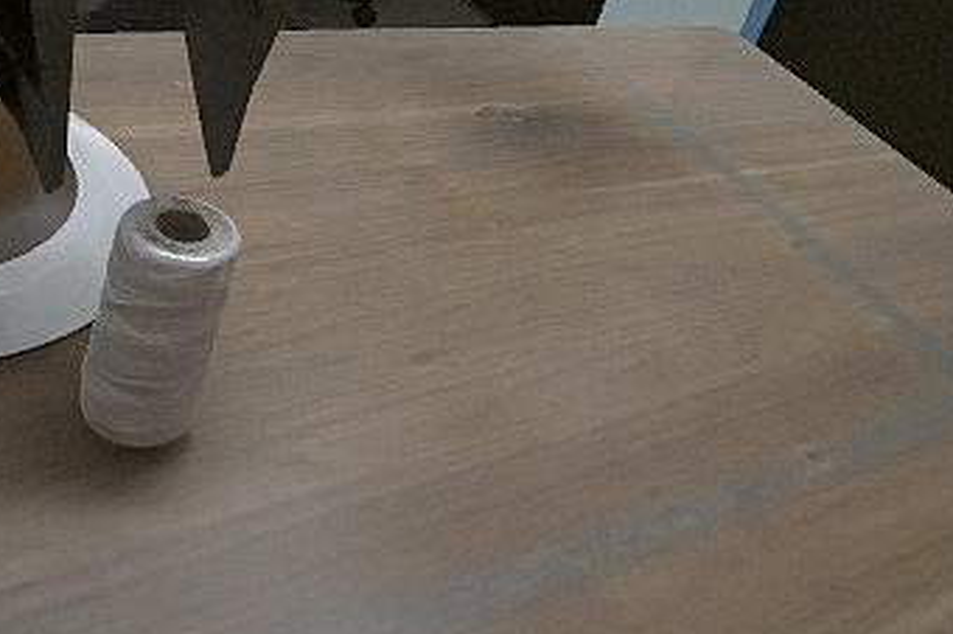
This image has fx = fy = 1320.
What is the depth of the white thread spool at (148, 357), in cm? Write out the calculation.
True size ~ 10.8 cm
Endpoints: (127, 445), (189, 196)
Size in pixels = sqrt((189 - 127)**2 + (445 - 196)**2) = 257 px
Depth = focal length * true size / size in pixels = 1320 * 10.8 / 257 = 55.5 cm
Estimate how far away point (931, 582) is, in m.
0.650
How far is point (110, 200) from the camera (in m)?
0.670
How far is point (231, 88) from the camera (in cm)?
56.8
